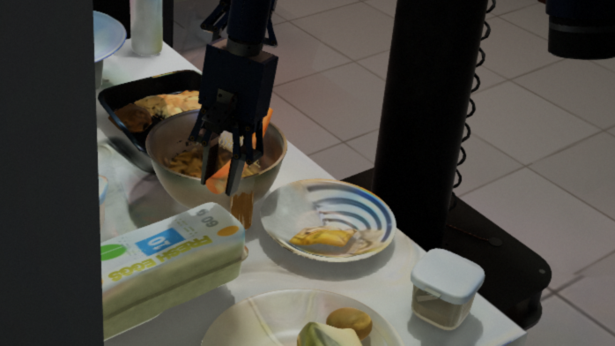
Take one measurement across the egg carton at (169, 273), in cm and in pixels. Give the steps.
Actual size: about 10.7 cm
Edges: (148, 225), (182, 302)
Size in pixels = sqrt((182 - 148)^2 + (302 - 225)^2) = 84 px
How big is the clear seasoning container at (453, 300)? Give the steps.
Actual size: about 9.6 cm
Edges: (426, 321), (457, 255)
Size in pixels = sqrt((457 - 426)^2 + (321 - 255)^2) = 73 px
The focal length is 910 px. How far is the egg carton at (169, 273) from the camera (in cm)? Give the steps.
Depth = focal length * actual size / size in pixels = 910 * 10.7 / 84 = 115.9 cm
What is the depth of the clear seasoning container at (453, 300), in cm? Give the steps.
Depth = focal length * actual size / size in pixels = 910 * 9.6 / 73 = 119.7 cm
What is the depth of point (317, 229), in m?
1.34
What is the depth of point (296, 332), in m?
1.17
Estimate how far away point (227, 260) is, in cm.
117.7
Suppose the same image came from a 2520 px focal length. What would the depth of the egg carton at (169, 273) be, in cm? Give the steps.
Depth = focal length * actual size / size in pixels = 2520 * 10.7 / 84 = 321.0 cm
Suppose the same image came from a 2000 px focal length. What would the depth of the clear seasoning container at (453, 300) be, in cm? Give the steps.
Depth = focal length * actual size / size in pixels = 2000 * 9.6 / 73 = 263.0 cm
